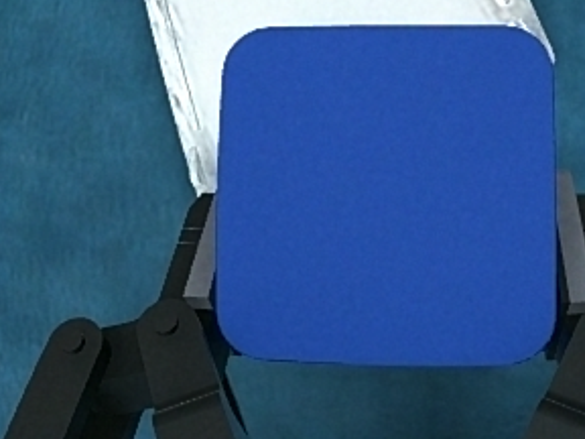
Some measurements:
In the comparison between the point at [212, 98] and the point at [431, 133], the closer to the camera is the point at [431, 133].
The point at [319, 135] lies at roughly 11.2 centimetres from the camera.
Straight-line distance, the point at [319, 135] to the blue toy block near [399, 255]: 2.5 centimetres.
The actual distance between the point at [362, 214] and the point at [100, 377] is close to 5.8 centimetres.
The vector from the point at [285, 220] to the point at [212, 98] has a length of 14.7 centimetres.
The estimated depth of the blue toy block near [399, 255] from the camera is 10.9 centimetres.
